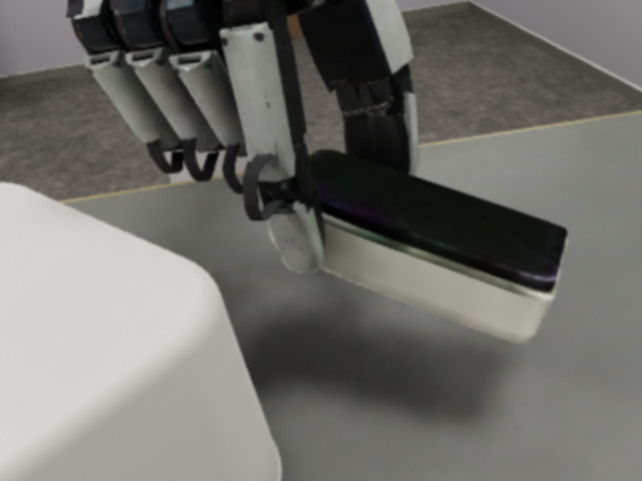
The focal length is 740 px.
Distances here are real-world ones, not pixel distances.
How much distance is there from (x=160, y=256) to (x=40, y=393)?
7.3cm

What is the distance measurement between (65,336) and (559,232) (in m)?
0.185

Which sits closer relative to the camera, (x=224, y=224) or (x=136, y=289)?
(x=136, y=289)

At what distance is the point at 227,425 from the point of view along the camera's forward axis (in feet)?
0.804

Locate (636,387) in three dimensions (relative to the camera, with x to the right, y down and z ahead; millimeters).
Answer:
(130, 60, 316)

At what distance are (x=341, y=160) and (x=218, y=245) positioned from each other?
0.157m

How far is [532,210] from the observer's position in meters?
0.449

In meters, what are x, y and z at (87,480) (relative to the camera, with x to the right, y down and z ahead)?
(-0.066, 0.067, 0.204)

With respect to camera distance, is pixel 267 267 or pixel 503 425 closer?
pixel 503 425

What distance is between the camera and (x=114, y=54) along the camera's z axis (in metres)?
0.257

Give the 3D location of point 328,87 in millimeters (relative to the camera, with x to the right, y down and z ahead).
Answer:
(3, -69, 331)

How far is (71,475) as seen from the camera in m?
0.199

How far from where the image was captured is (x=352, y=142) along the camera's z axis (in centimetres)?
32.5

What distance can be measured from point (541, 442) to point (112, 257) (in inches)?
7.04

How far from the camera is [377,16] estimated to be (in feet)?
0.994

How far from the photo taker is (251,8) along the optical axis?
8.97 inches

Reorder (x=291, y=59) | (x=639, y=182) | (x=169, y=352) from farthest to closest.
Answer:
(x=639, y=182), (x=291, y=59), (x=169, y=352)

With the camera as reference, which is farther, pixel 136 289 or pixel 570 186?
pixel 570 186

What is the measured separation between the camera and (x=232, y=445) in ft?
0.815

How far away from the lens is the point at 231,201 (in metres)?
0.496

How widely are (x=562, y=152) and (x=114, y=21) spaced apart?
1.153ft

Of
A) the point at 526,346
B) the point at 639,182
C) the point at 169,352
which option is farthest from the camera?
the point at 639,182

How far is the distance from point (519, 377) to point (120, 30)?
217 mm
